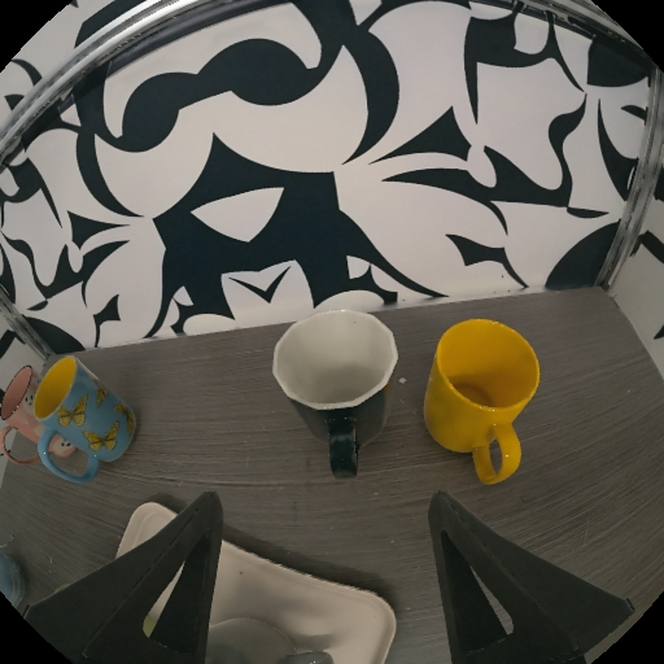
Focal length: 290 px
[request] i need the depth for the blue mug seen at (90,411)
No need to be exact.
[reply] Roughly 22 centimeters from the viewpoint.
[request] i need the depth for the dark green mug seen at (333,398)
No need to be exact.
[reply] Roughly 29 centimeters from the viewpoint.
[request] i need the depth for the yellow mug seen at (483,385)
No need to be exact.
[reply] Roughly 26 centimeters from the viewpoint.
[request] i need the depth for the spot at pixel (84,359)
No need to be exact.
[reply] Roughly 40 centimeters from the viewpoint.
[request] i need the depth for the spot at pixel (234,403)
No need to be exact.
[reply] Roughly 31 centimeters from the viewpoint.
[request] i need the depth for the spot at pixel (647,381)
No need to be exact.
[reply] Roughly 22 centimeters from the viewpoint.
